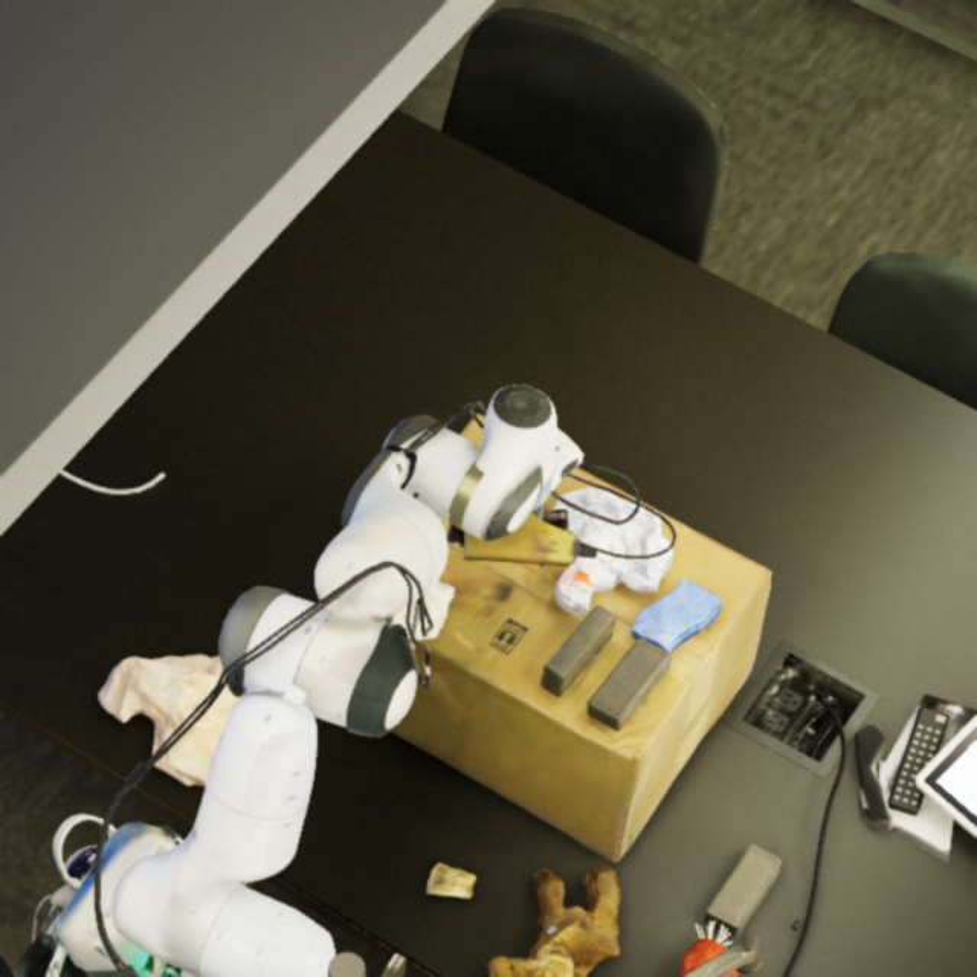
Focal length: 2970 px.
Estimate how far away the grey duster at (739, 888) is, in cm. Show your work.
Actual size ~ 5.2 cm
Opposite edges: (726, 879), (760, 902)
Size in pixels = sqrt((760 - 726)**2 + (902 - 879)**2) = 41 px
Distance = focal length * actual size / size in pixels = 2970 * 5.2 / 41 = 376.7 cm
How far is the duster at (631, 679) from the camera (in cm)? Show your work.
Actual size ~ 12.5 cm
Opposite edges: (599, 721), (658, 647)
Size in pixels = sqrt((658 - 599)**2 + (721 - 647)**2) = 95 px
Distance = focal length * actual size / size in pixels = 2970 * 12.5 / 95 = 390.8 cm
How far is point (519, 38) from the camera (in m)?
4.73
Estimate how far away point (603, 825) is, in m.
3.87
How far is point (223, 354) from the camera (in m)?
4.39
